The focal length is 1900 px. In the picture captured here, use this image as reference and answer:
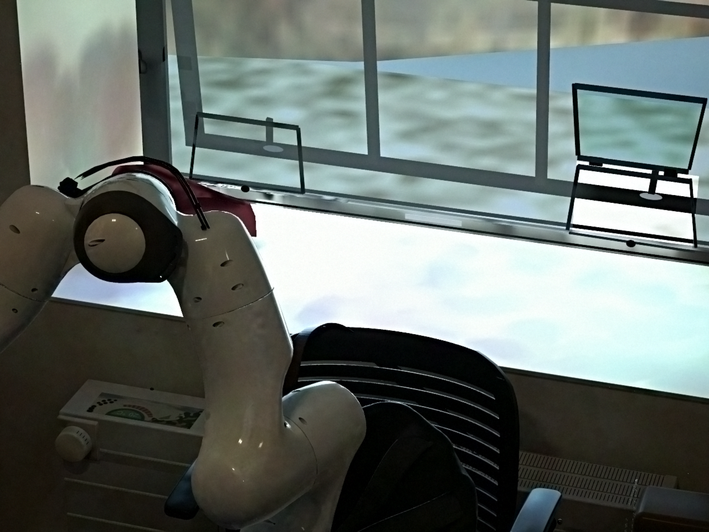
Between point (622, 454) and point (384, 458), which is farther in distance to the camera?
point (622, 454)

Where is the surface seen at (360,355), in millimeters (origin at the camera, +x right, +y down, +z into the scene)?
(10, 144, 3052)

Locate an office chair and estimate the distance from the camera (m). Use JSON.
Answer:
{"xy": [432, 361], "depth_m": 3.018}

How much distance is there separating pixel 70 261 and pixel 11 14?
1.117 metres

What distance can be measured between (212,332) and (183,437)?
3.823ft

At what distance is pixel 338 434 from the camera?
7.359 ft

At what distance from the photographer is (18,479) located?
3617 millimetres

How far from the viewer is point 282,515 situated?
2.279 metres

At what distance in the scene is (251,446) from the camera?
2.155 metres

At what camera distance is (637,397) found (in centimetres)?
313.4

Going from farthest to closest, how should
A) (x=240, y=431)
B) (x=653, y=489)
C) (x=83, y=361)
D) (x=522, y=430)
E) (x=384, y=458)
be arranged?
1. (x=83, y=361)
2. (x=522, y=430)
3. (x=653, y=489)
4. (x=384, y=458)
5. (x=240, y=431)

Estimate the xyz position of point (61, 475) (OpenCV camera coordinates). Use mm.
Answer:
(-552, 395, 3581)

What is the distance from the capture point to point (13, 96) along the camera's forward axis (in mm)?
3255

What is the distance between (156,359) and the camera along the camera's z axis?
3399mm

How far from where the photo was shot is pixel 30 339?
3466mm

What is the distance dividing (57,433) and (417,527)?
3.303ft

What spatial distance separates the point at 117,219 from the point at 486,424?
104.3cm

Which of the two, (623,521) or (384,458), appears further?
(623,521)
